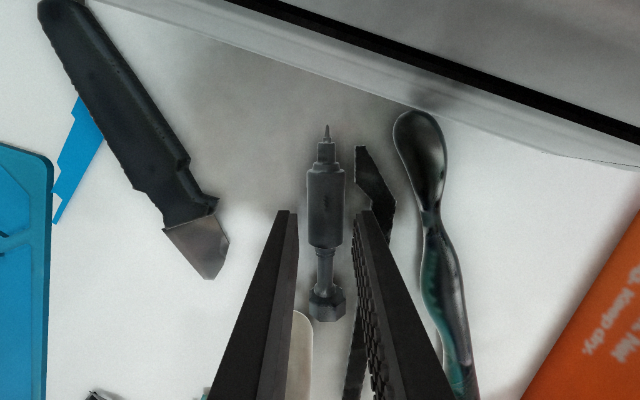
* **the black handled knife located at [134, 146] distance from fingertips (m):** 0.084
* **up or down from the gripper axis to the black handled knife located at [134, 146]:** up
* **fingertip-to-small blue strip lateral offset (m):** 0.101 to the left
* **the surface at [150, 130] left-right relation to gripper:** left
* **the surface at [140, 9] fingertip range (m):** 0.099
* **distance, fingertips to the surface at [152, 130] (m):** 0.080
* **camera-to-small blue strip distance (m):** 0.107
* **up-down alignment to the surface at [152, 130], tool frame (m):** 0.037 up
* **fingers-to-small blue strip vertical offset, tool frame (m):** 0.031 up
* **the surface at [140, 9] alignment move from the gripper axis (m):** 0.060 to the left, then 0.076 up
